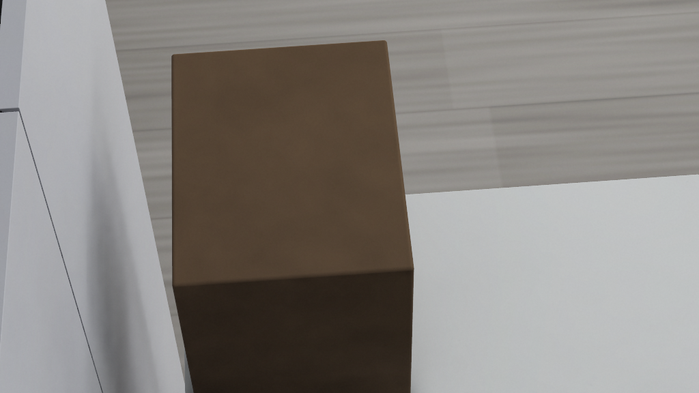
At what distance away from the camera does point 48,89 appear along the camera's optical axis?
1154mm

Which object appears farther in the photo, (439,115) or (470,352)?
(439,115)

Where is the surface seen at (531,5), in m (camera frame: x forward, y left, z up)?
(2.772, -0.331, 0.347)

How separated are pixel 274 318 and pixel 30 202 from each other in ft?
1.035

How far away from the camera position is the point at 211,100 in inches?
53.94

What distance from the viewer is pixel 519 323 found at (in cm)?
148.0

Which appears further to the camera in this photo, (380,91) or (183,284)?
(380,91)

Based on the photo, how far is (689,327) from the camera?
4.836 ft

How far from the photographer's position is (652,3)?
9.087 ft

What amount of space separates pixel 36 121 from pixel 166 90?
62.34 inches

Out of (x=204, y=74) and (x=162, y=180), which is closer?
(x=204, y=74)

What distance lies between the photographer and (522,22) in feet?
9.015

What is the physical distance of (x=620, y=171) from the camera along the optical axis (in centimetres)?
253.8

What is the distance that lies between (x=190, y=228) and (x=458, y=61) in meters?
1.470

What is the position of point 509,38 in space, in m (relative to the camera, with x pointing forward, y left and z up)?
(2.724, -0.286, 0.283)

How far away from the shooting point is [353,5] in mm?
2780

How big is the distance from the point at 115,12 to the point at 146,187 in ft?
1.359
